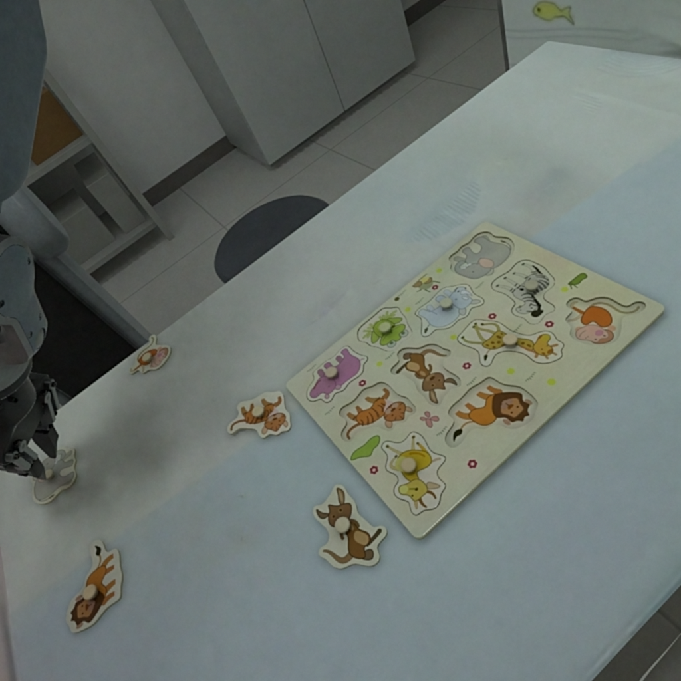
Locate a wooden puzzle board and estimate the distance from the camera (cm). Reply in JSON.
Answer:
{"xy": [592, 322], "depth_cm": 46.7}

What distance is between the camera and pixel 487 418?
0.45 m

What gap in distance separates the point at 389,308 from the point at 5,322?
1.157 feet

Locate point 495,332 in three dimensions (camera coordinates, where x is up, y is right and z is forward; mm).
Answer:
(8, 147, 494)

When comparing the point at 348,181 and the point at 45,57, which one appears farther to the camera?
the point at 348,181

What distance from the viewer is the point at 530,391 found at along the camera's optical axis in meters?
0.44

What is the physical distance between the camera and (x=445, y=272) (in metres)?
0.57

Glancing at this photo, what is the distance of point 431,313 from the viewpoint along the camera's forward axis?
21.14 inches

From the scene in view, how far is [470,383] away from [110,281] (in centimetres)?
221.1

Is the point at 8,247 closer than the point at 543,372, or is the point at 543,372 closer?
the point at 8,247

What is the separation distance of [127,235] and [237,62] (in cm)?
86.5

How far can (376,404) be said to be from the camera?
0.49 meters

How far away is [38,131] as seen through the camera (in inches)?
76.72

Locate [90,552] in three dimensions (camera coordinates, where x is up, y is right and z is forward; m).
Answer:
(-0.204, -0.241, 0.505)

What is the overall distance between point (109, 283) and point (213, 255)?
0.53 m

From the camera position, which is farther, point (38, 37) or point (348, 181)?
point (348, 181)

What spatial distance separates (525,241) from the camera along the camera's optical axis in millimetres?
554

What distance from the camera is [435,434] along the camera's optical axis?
0.45 metres
